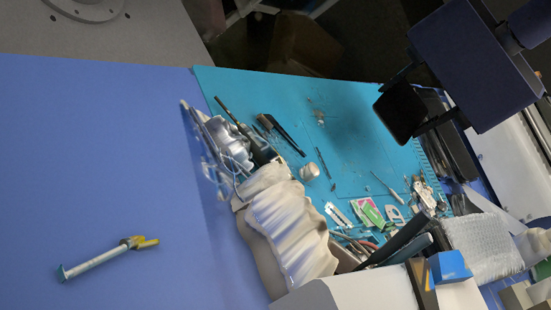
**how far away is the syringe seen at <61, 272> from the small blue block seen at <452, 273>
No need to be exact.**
about 40 cm

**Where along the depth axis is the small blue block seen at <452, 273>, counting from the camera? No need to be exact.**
about 95 cm

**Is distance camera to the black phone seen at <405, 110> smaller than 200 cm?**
yes

